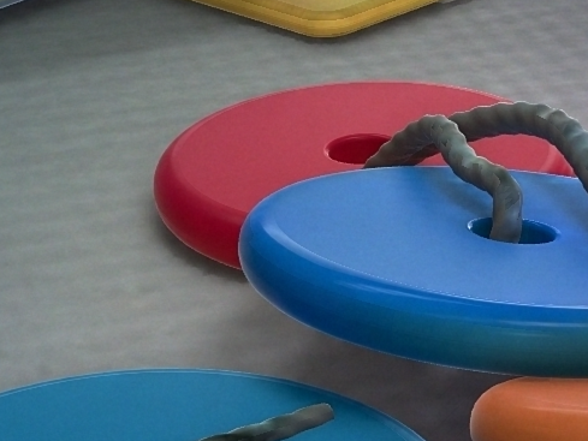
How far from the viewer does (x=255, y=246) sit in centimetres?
47.3

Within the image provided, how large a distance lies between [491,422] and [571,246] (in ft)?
0.242

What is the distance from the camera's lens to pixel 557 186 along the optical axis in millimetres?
523

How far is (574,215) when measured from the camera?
50.2 centimetres

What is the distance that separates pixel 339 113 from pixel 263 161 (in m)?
0.033

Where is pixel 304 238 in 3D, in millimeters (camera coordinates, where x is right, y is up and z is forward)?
(2, -3, 471)

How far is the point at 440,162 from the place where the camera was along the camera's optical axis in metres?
0.564

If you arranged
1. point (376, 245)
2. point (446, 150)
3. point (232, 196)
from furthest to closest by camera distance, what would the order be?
point (232, 196)
point (446, 150)
point (376, 245)

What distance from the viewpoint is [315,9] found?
681 millimetres

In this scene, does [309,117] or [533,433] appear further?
[309,117]

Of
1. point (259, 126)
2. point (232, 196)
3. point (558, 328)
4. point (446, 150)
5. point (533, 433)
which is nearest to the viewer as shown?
point (533, 433)

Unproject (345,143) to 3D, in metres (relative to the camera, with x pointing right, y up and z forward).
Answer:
(0.012, 0.018, 0.581)

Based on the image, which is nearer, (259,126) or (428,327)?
(428,327)

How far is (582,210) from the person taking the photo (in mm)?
506

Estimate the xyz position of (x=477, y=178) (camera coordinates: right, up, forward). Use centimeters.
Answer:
(3.6, 0.8, 49.4)

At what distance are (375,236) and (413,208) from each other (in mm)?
23

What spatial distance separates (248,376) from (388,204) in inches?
1.93

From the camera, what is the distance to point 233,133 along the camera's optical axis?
1.923ft

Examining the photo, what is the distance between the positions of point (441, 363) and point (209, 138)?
0.153 metres

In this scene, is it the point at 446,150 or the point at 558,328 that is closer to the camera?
the point at 558,328

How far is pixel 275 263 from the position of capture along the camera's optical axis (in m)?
0.464

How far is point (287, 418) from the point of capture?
45.3cm

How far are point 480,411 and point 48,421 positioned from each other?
0.282 ft
